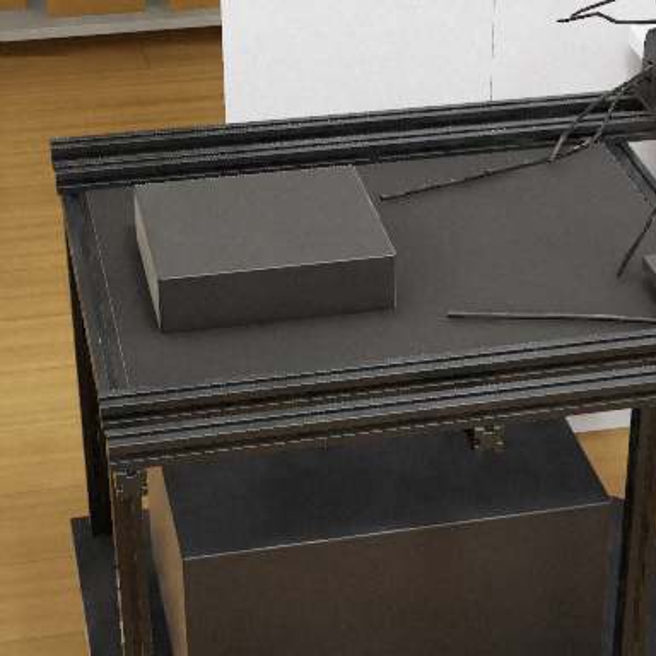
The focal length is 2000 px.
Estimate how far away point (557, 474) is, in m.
2.363
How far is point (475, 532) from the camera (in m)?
2.288
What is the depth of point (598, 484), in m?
2.346
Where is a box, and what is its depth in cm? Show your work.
Pixel: (199, 250)
Edges: (141, 260), (386, 234)
Size in pixels = √((386 - 141)² + (260 - 234)²) = 246 px
Real size ≈ 27.1 cm
Distance = focal length × real size / size in pixels = 2000 × 27.1 / 246 = 220.3 cm
